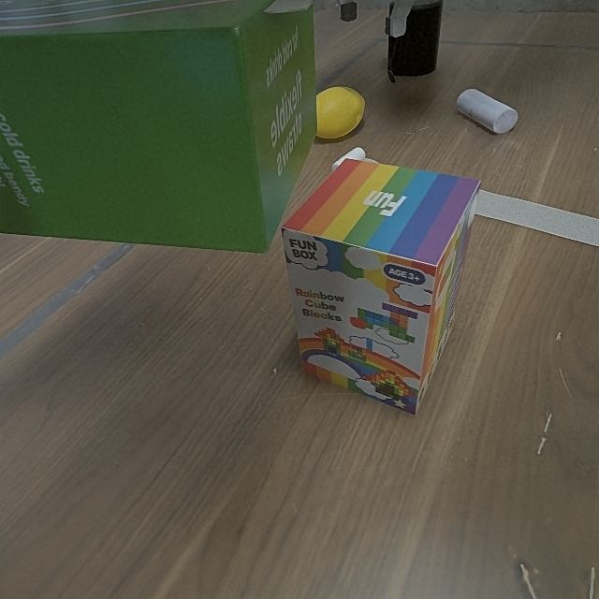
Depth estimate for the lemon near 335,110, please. 22.0 in
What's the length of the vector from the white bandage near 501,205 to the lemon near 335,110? 9.3 in
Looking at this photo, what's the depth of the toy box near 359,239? 8.9 in
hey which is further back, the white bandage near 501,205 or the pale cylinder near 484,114 The pale cylinder
